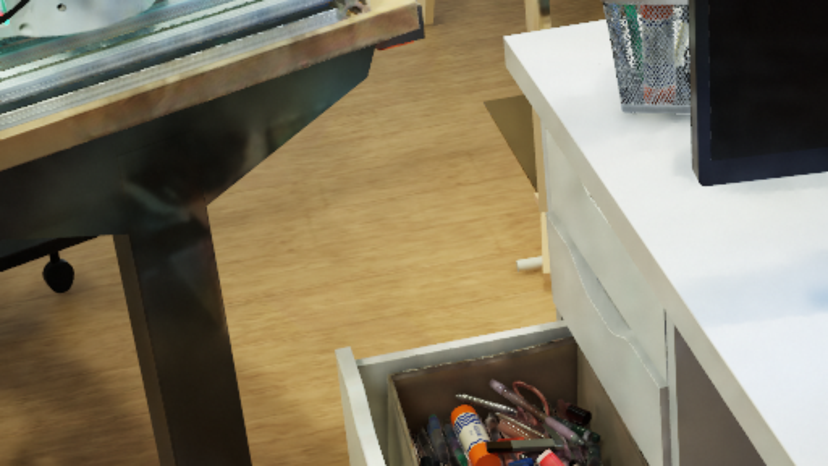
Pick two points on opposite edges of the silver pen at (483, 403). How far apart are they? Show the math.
Real span ≈ 6.4 cm
Opposite edges: (456, 395), (517, 413)
Span in the image = √((517 − 456)² + (413 − 395)²) = 64 px
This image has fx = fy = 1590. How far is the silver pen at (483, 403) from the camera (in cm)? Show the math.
Distance from the camera = focal length × real span / span in the image = 1590 × 6.4 / 64 = 159.0 cm
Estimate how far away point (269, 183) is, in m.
3.008
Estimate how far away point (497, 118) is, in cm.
314.4
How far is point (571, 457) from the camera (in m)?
1.521
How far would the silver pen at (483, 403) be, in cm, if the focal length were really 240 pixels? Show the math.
Distance from the camera = focal length × real span / span in the image = 240 × 6.4 / 64 = 24.0 cm
